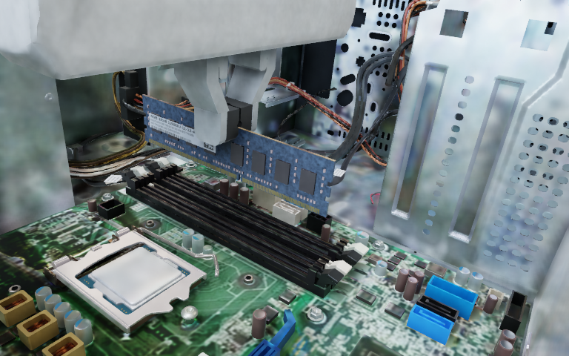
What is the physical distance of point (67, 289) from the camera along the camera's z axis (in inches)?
7.61

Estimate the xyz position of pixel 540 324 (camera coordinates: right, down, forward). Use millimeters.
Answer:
(108, 62, 176)

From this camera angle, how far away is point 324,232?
0.240 metres

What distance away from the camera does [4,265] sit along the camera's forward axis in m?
0.204

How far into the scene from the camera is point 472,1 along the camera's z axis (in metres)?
0.203

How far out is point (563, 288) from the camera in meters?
0.155

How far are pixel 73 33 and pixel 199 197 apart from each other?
155mm

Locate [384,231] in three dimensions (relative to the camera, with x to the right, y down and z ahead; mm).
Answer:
(66, 35, 273)

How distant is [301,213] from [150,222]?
9.2cm

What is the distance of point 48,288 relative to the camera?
0.181m

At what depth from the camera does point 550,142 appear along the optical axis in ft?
0.660

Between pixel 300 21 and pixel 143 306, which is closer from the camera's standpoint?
pixel 143 306

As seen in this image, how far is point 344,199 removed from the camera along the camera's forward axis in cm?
31.7

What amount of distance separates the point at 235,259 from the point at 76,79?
8.85 inches

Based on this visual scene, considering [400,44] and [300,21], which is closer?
[300,21]

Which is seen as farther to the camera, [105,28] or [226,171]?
[226,171]

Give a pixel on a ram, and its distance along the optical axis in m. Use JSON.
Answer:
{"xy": [313, 170], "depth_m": 0.197}

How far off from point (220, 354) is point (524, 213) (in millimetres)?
168
